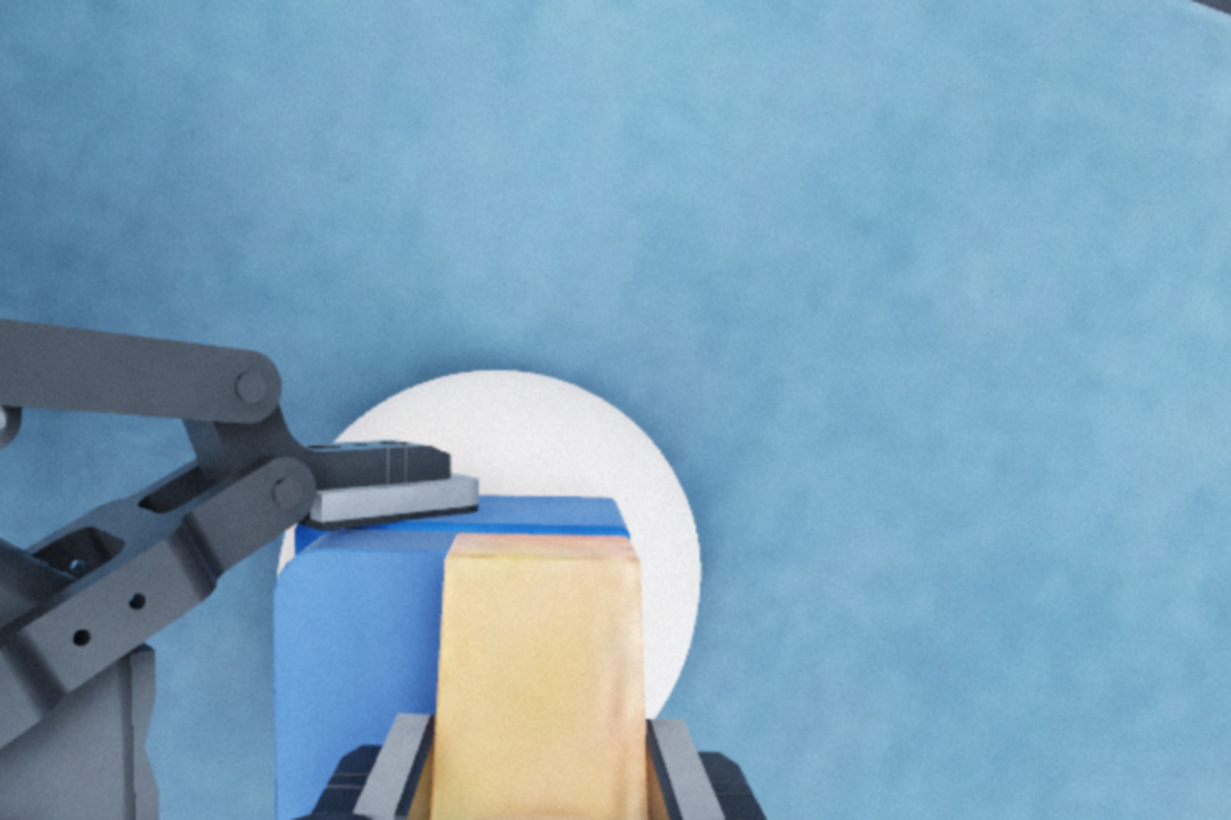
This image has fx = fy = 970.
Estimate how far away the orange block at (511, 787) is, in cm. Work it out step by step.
Actual size ≈ 3.0 cm
Edges: (432, 787), (647, 787)
Size in the image = 647 − 432 = 215 px
Distance = focal length × actual size / size in the image = 970 × 3.0 / 215 = 13.5 cm
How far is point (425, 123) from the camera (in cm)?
26.1
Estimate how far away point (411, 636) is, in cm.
16.4
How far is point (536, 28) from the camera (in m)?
0.258
